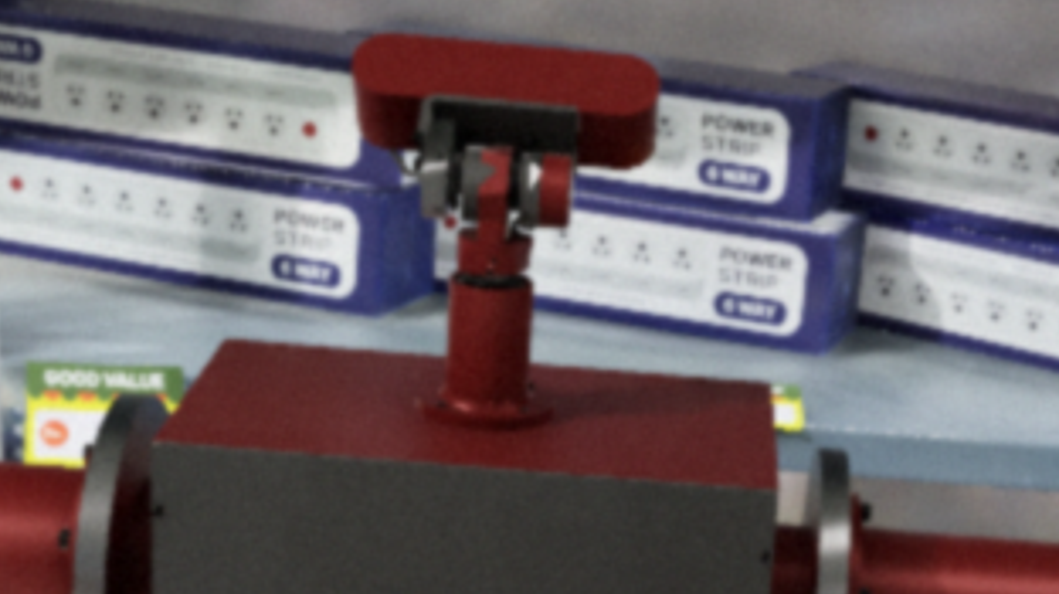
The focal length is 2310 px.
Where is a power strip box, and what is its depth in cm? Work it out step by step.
Location: (235, 110)
Edge pixels: (167, 155), (187, 14)
Span in the image = √((187 − 167)² + (155 − 14)²) = 142 px
True span ≈ 10.9 cm
Distance from the camera = focal length × true span ÷ span in the image = 2310 × 10.9 ÷ 142 = 177.3 cm
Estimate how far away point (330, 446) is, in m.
1.13
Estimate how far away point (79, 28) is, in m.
1.68
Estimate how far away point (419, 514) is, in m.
1.13
